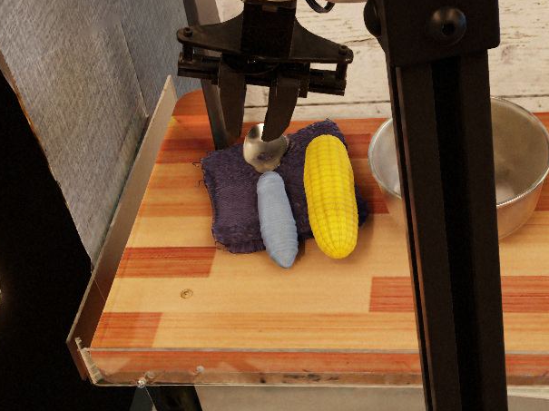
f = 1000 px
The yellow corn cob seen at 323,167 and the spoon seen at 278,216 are 44 millimeters apart.
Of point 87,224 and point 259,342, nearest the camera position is point 259,342.
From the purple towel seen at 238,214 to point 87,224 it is 110 millimeters.
